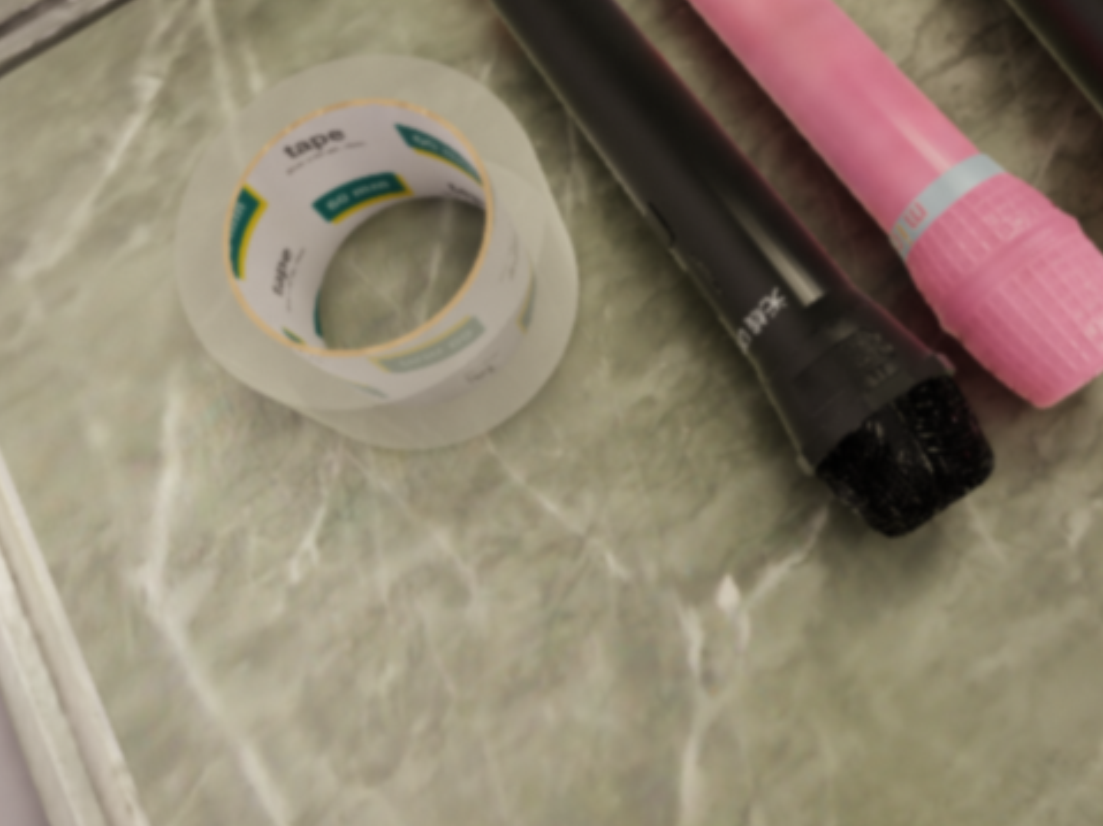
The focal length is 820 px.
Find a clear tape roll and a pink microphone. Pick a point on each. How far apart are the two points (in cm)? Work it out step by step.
Clear tape roll: at (491, 355), depth ≈ 23.0 cm
Pink microphone: at (1071, 295), depth ≈ 21.9 cm
Difference in the image plane ≈ 15.8 cm
Depth difference = 23.0 - 21.9 = 1.1 cm
Straight-line distance = sqrt(difference in the image plane^2 + depth difference^2) = sqrt(15.8^2 + 1.1^2) = 15.8 cm
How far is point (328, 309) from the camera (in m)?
0.290
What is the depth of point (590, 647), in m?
0.257
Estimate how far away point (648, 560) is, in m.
0.261
